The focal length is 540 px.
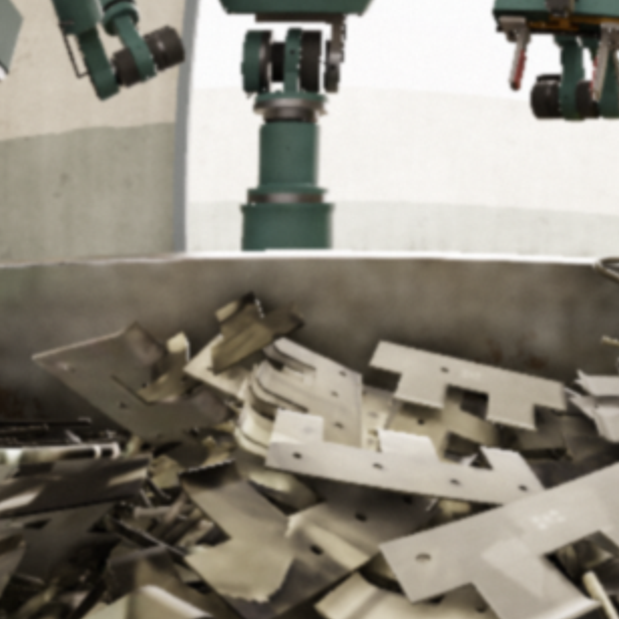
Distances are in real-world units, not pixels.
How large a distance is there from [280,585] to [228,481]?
4.3cm

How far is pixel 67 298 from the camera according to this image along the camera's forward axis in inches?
11.56

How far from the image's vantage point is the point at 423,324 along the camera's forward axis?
0.948 ft

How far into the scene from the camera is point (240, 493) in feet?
0.504

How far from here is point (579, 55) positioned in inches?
25.35

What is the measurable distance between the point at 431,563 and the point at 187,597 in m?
0.066

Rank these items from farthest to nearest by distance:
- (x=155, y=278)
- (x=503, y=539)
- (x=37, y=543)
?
(x=155, y=278)
(x=37, y=543)
(x=503, y=539)

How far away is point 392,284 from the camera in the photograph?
285 mm

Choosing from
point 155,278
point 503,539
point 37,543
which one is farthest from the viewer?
point 155,278

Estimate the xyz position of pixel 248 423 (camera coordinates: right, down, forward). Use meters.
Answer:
(-0.023, 0.041, 0.196)

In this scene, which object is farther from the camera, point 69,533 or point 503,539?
point 69,533

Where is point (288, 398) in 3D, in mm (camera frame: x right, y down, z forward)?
(-9, 38, 228)

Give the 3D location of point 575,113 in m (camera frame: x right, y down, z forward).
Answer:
(0.362, -0.284, 0.658)

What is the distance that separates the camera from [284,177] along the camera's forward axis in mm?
819

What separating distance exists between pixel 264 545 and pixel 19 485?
0.090 meters

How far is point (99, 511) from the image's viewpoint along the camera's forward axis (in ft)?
0.608

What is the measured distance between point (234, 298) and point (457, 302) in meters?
0.121

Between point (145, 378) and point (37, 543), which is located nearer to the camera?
point (37, 543)

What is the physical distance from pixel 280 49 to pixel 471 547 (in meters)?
0.821

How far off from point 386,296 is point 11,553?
0.217 metres

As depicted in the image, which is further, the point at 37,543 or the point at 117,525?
the point at 37,543

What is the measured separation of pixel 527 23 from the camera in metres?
0.456

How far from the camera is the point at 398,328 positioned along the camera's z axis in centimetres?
29.0
